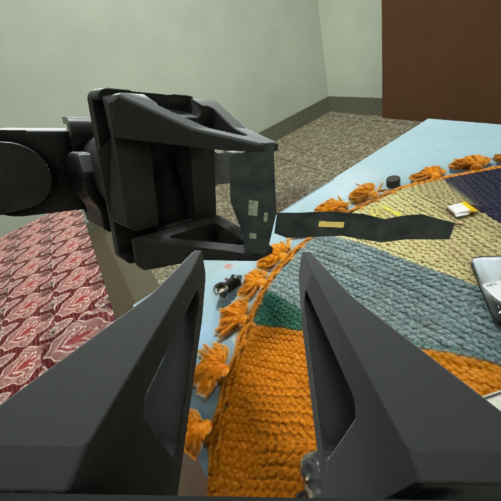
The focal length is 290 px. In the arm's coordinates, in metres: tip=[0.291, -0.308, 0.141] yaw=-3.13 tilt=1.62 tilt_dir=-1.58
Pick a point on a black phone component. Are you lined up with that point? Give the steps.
Black phone component: pixel (259, 216)
Where the gripper would land if lowered vertically: (308, 408)
Gap right in the picture ~ 0.002 m
Gap up in the picture ~ 0.033 m
Picture right, in the arm's axes = (cos(yaw), sin(yaw)) = (cos(-3.13), sin(-3.13)) = (-1.000, -0.012)
Picture up, in the arm's axes = (-sin(yaw), cos(yaw)) = (0.012, -1.000)
Move = gap right * picture right + gap up * picture up = 0.002 * (-1.000, -0.012) + 0.033 * (0.012, -1.000) = (-0.002, -0.033) m
Goal = tip + move = (0.291, -0.308) + (-0.002, -0.033) = (0.289, -0.341) m
Distance to move = sqrt((-0.002)**2 + (-0.033)**2) = 0.033 m
Lined up (within 0.02 m)? 0.033 >= 0.02, so no
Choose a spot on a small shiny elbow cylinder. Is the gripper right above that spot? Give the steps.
Small shiny elbow cylinder: pixel (227, 288)
Where the gripper would land if lowered vertically: (308, 408)
Gap right in the picture ~ -0.064 m
Gap up in the picture ~ 0.120 m
Picture right, in the arm's axes = (cos(yaw), sin(yaw)) = (cos(-3.13), sin(-3.13)) = (-1.000, -0.012)
Picture up, in the arm's axes = (-sin(yaw), cos(yaw)) = (0.012, -1.000)
Move = gap right * picture right + gap up * picture up = -0.064 * (-1.000, -0.012) + 0.120 * (0.012, -1.000) = (0.065, -0.119) m
Goal = tip + move = (0.291, -0.308) + (0.065, -0.119) = (0.356, -0.427) m
Distance to move = sqrt(0.065**2 + (-0.119)**2) = 0.136 m
Lined up (within 0.02 m)? 0.136 >= 0.02, so no
